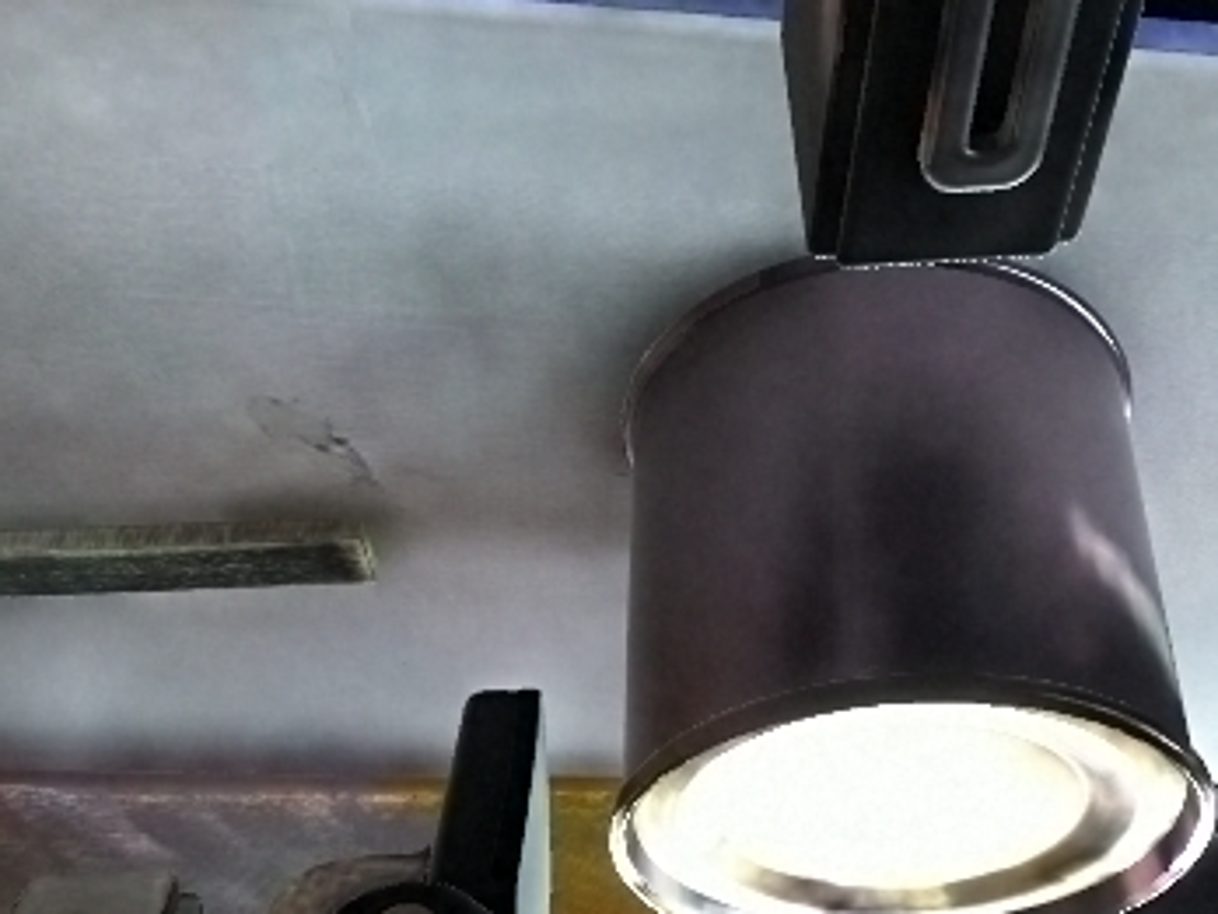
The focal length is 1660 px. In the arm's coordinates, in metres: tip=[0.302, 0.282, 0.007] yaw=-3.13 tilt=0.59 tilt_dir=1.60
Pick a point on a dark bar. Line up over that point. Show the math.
Dark bar: at (274, 558)
Spot straight below the gripper: (896, 424)
Gap right in the picture ≈ -0.077 m
Gap up in the picture ≈ -0.025 m
Picture right, in the arm's axes = (cos(yaw), sin(yaw)) = (cos(-3.13), sin(-3.13)) = (-1.000, -0.012)
Picture up, in the arm's axes = (-sin(yaw), cos(yaw)) = (0.012, -1.000)
Move = gap right × picture right + gap up × picture up = -0.077 × (-1.000, -0.012) + (-0.025) × (0.012, -1.000) = (0.077, 0.026) m
New position = tip + move = (0.302, 0.282) + (0.077, 0.026) = (0.379, 0.308) m
Length of the move = √(0.077² + 0.026²) = 0.081 m
Lined up before the move (within 0.02 m)? 0.081 ≥ 0.02, so no
